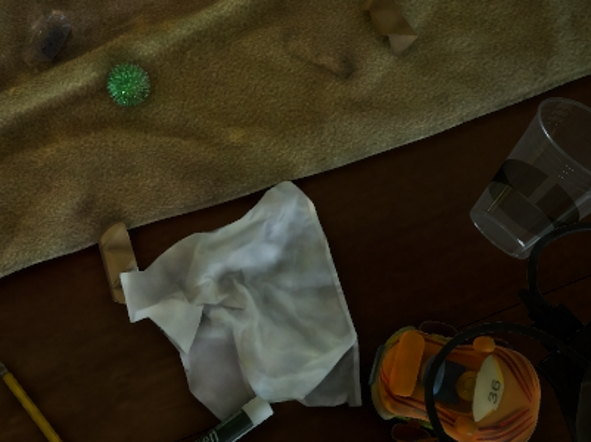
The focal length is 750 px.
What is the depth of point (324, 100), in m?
0.676
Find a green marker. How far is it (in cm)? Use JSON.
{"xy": [245, 419], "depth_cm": 58.5}
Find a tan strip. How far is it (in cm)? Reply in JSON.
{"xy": [121, 249], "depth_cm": 64.4}
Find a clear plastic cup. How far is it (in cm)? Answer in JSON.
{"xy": [550, 170], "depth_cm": 57.5}
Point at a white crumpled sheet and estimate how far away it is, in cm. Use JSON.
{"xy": [266, 274], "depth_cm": 62.6}
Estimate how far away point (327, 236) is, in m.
0.648
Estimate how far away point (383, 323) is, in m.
0.620
